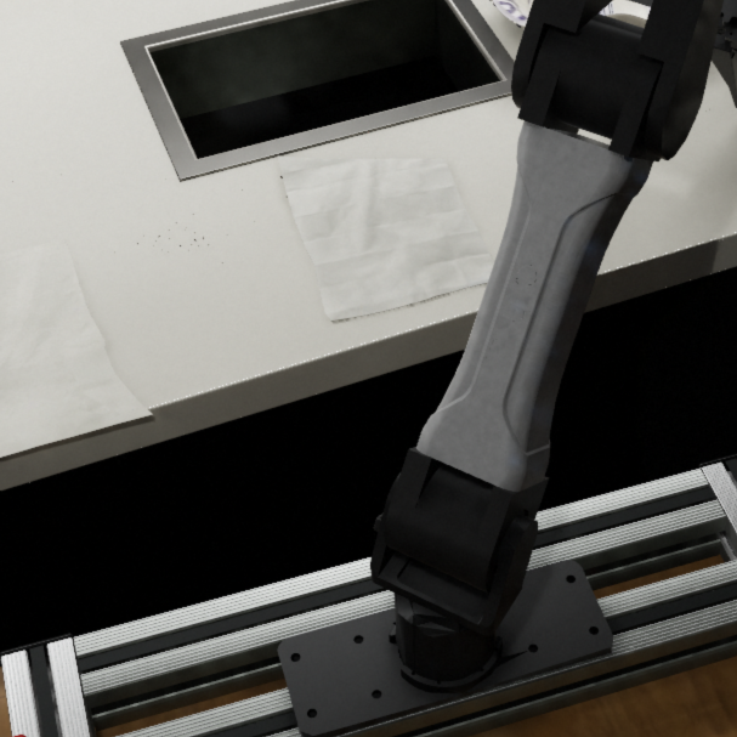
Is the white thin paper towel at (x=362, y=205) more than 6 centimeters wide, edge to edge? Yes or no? yes
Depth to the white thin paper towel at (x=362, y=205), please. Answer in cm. approx. 114.6 centimeters
